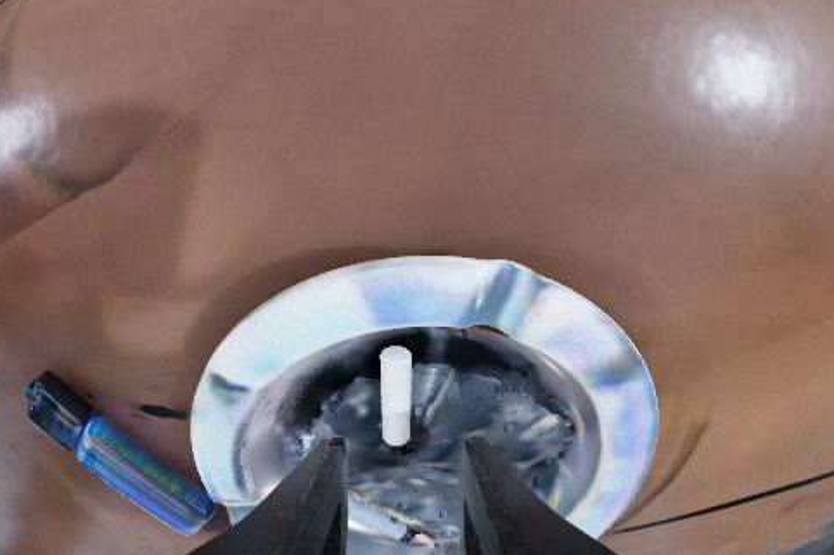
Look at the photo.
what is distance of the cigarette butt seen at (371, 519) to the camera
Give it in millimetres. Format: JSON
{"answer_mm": 125}
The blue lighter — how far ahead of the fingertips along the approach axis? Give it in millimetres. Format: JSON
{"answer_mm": 11}
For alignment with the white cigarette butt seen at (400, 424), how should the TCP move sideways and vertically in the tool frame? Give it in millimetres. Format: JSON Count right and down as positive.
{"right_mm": 0, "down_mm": -3}
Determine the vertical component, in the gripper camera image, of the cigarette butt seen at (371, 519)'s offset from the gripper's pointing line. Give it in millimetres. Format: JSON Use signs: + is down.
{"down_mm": 39}
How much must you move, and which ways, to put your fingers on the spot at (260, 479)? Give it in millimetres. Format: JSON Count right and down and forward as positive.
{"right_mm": -39, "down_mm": 18, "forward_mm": 8}
